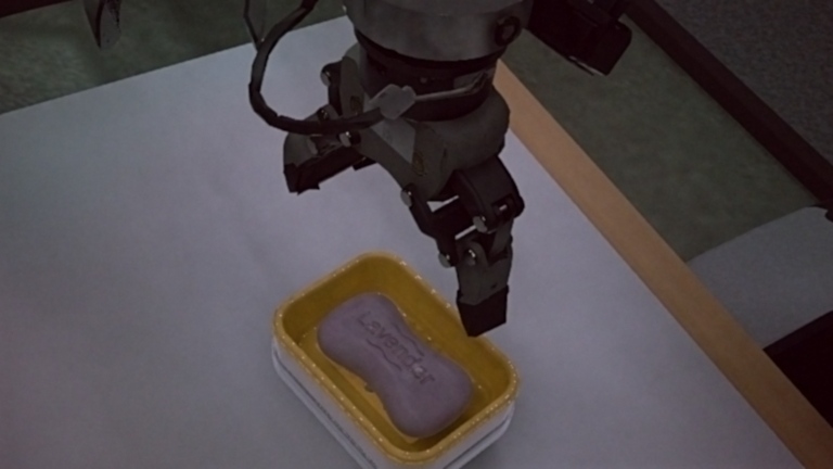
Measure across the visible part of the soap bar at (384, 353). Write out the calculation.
Physical span ≈ 9.5 cm
Edges: (337, 306), (453, 422)
Apparent span = √((453 − 337)² + (422 − 306)²) = 164 px
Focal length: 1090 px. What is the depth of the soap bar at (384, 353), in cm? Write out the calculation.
Depth = focal length × physical span / apparent span = 1090 × 9.5 / 164 = 63.1 cm
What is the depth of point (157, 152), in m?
0.759
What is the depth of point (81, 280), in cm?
68.3
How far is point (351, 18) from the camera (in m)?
0.411
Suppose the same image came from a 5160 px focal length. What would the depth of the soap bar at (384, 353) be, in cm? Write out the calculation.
Depth = focal length × physical span / apparent span = 5160 × 9.5 / 164 = 298.9 cm
